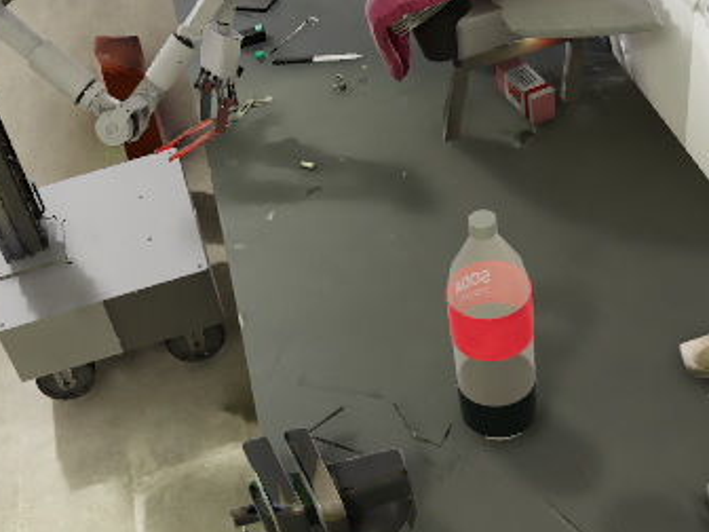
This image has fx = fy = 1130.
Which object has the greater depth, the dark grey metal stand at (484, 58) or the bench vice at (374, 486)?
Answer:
The dark grey metal stand.
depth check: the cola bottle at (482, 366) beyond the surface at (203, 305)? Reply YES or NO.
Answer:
NO.
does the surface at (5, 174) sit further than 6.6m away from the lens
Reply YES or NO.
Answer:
NO.
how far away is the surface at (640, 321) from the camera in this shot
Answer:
About 1.78m.
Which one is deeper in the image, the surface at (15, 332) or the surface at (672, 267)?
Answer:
The surface at (15, 332).
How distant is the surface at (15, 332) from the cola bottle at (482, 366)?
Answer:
About 1.62m.
